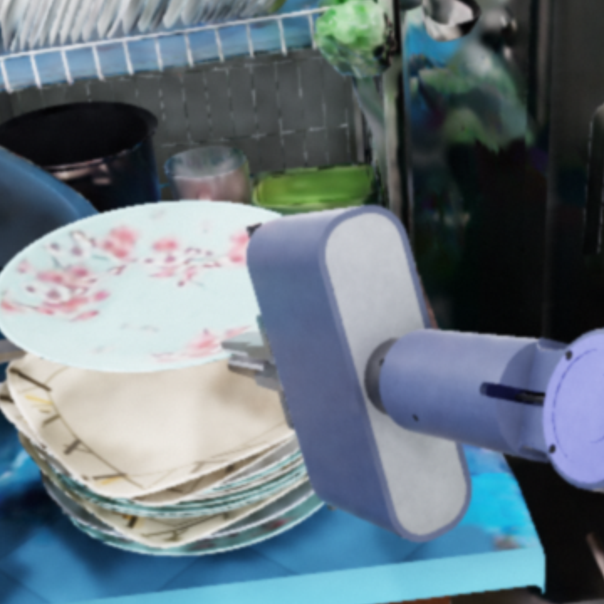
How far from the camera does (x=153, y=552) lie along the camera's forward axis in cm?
75.8

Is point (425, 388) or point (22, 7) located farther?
point (22, 7)

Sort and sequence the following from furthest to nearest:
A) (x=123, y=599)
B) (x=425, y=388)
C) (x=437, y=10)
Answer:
(x=437, y=10), (x=123, y=599), (x=425, y=388)

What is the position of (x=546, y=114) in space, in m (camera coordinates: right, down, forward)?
(0.303, -0.232, 1.407)

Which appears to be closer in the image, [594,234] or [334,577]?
[334,577]

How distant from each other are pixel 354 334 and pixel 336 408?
0.144 ft

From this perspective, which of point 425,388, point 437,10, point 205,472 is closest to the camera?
point 425,388

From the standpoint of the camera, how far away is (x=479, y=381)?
43.3cm

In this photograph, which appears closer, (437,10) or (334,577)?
(334,577)

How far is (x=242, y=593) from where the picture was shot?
0.764 metres

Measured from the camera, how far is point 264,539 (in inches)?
30.05

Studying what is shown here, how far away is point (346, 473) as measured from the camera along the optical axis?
0.553 m

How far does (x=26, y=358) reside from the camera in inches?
33.31

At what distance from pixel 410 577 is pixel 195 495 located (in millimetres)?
167

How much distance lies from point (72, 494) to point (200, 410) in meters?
0.104

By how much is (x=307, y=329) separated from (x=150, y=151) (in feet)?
2.681

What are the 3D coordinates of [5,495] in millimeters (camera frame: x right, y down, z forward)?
(-223, 146, 858)

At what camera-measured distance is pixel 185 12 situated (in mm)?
1236

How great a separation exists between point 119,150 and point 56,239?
0.612m

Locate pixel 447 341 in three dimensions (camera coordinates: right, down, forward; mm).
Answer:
(60, 16, 470)

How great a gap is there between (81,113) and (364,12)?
0.480 meters

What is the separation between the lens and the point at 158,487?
0.702m

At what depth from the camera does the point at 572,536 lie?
4.973ft
